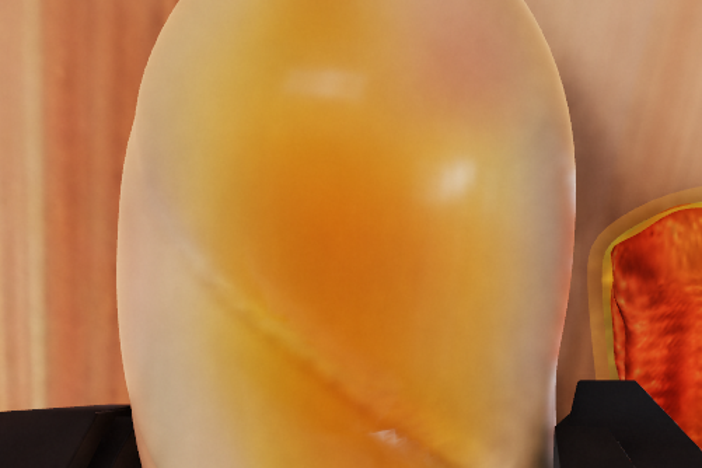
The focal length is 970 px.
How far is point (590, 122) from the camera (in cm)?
10.1
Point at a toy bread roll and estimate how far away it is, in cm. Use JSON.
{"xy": [387, 195], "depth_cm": 5.7}
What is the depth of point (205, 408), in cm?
6.5
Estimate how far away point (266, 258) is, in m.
0.059
